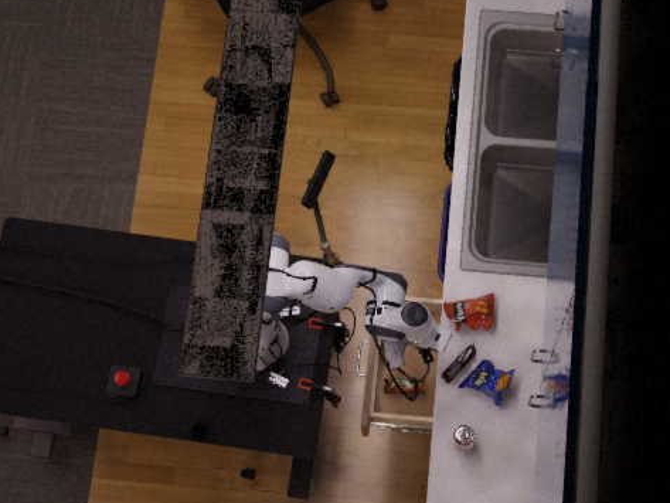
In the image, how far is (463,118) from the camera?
15.190ft

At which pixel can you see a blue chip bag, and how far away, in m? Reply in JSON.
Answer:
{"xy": [492, 381], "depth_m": 4.307}

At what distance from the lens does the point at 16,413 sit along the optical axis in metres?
4.51

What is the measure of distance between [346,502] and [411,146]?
1.29m

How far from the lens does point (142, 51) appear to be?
18.684 ft

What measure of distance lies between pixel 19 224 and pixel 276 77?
82.83 inches

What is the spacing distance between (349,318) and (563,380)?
228.2 centimetres

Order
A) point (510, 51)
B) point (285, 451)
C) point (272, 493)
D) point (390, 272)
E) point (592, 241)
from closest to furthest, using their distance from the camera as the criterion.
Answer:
1. point (592, 241)
2. point (390, 272)
3. point (285, 451)
4. point (510, 51)
5. point (272, 493)

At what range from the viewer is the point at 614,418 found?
2.91 metres

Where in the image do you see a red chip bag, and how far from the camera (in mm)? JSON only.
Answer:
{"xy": [480, 318], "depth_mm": 4385}

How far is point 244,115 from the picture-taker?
2.76 m

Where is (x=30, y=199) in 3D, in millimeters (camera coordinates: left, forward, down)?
(1081, 5531, -186)

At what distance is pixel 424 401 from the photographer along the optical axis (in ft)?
14.82

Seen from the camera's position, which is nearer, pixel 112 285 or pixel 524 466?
pixel 524 466

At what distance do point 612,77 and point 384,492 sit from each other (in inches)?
102.04

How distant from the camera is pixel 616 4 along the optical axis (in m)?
2.87

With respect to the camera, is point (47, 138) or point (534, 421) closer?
point (534, 421)

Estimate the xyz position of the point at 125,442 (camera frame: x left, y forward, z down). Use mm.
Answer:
(705, 5237, 643)

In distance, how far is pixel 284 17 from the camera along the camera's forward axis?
2819mm
